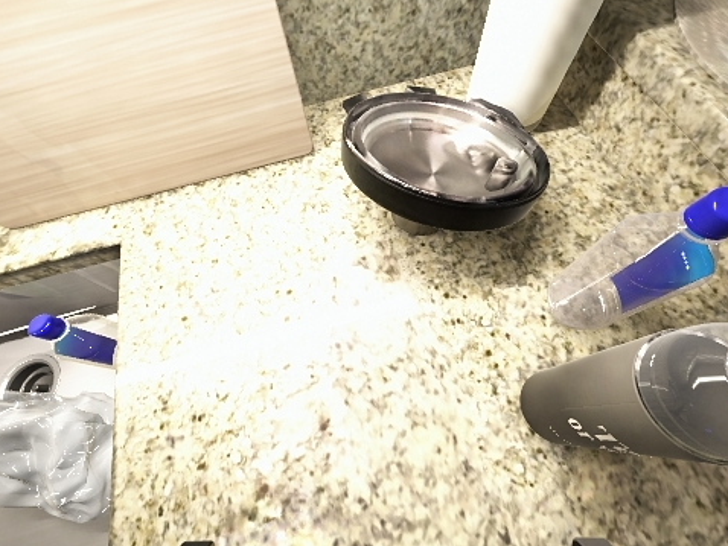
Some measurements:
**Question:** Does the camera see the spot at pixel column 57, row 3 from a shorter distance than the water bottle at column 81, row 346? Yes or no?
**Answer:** Yes

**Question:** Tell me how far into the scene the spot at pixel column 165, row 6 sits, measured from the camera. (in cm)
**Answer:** 35.1 cm

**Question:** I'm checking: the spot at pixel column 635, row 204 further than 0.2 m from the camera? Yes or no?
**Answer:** Yes

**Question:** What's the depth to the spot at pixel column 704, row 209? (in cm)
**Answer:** 20.6 cm

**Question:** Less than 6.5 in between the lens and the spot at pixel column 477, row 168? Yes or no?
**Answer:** No

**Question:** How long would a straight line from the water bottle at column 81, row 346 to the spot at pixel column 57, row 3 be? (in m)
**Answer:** 0.379 m

